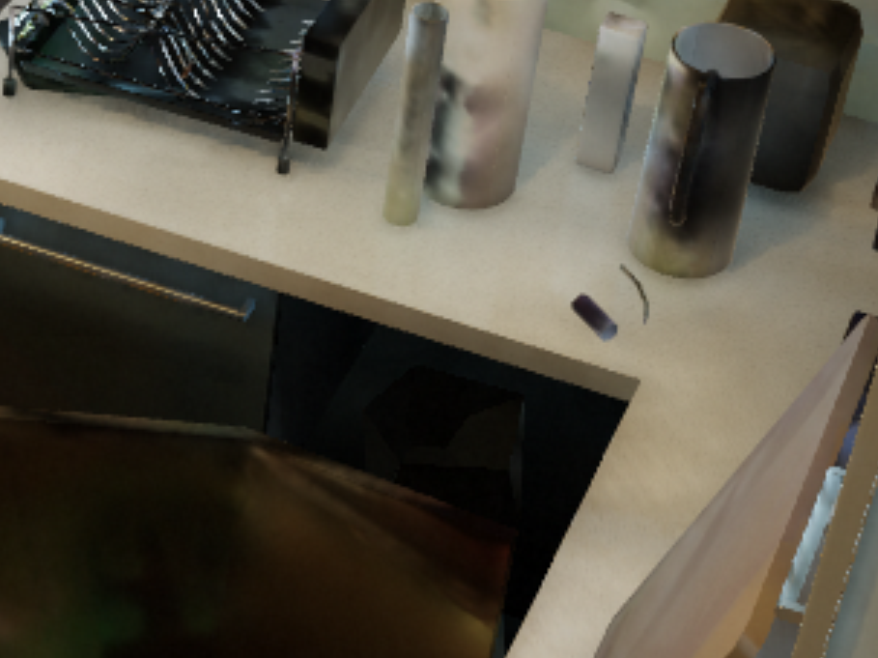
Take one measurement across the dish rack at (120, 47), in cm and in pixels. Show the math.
Real size ≈ 43.1 cm
Opposite edges: (29, 4), (384, 55)
Size in the image = sqrt((384 - 29)^2 + (55 - 4)^2) = 359 px
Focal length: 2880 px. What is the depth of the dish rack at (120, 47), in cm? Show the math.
Depth = focal length * real size / size in the image = 2880 * 43.1 / 359 = 345.8 cm
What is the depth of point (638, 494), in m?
3.004
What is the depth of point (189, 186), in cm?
335.9
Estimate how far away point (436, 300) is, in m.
3.230
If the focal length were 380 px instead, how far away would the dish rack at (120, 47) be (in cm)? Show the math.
Depth = focal length * real size / size in the image = 380 * 43.1 / 359 = 45.6 cm
